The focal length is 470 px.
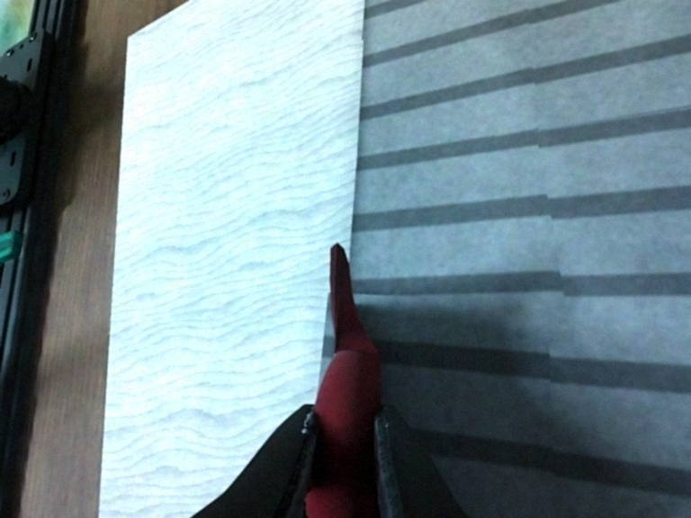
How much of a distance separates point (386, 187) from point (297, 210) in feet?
0.146

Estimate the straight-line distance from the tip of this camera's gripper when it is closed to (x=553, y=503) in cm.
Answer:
7.6

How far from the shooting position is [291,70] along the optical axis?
9.16 inches

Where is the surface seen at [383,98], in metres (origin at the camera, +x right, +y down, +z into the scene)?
(0.016, -0.067, 0.197)

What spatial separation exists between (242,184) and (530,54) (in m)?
0.134

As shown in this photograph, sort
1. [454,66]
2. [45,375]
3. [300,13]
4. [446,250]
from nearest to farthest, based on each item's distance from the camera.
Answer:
[446,250] < [454,66] < [300,13] < [45,375]

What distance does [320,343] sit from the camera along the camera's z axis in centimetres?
18.2

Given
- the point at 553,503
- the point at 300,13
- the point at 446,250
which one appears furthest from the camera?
the point at 300,13

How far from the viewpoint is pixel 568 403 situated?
137 millimetres

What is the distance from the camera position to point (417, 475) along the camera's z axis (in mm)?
65

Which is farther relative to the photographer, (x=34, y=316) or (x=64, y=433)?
(x=34, y=316)

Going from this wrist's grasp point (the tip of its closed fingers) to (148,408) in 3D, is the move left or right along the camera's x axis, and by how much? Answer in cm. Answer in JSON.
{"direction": "left", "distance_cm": 8.9}

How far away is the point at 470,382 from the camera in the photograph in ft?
0.480

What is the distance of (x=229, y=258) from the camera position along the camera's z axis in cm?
21.5

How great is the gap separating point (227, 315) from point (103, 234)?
254 millimetres

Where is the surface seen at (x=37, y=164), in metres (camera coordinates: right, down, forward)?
(-0.289, -0.089, 0.443)

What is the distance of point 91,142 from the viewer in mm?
451

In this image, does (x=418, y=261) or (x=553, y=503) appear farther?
(x=418, y=261)

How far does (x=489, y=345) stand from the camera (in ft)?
0.485

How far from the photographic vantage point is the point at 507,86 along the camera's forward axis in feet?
0.569

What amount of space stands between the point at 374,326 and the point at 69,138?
0.444 m

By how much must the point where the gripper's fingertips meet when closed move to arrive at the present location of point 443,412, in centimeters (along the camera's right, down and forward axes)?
(3.0, 1.3, 5.1)

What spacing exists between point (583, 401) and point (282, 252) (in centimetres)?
12.5

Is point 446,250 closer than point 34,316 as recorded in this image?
Yes

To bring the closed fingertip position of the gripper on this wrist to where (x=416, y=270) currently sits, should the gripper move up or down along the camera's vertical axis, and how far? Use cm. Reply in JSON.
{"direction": "up", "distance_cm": 3.0}

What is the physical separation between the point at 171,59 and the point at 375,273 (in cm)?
20.0

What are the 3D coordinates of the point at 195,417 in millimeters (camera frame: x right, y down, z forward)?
(-63, 67, 198)
